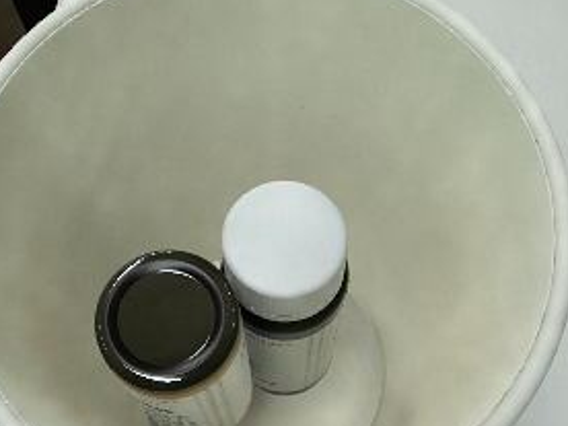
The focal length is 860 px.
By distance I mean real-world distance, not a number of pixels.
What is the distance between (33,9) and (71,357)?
0.725 meters

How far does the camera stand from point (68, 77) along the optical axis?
0.455ft

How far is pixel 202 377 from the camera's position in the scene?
13.3 cm

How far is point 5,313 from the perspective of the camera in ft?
0.424

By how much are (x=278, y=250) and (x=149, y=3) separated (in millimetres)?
45

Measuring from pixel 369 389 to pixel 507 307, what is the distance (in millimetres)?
86

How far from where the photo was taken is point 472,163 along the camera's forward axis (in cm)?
14.2

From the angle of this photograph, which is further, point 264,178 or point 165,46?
point 264,178

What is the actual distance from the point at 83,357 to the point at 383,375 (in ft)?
0.253

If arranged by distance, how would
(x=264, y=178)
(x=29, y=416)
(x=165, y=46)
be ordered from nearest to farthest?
(x=29, y=416) → (x=165, y=46) → (x=264, y=178)

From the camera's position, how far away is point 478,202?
0.471 ft

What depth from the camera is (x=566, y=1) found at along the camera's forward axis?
26.2 centimetres

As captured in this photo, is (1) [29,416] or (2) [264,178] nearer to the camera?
(1) [29,416]

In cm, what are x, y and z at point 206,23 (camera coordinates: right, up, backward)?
(-1.3, 3.2, -14.6)

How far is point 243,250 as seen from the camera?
14.0cm

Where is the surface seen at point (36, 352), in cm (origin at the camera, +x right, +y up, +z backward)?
(-4.1, -2.3, -13.7)

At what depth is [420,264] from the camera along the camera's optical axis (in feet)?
0.572

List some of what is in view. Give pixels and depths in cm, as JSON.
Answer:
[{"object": "white vial", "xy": [282, 336], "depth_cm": 15.5}]
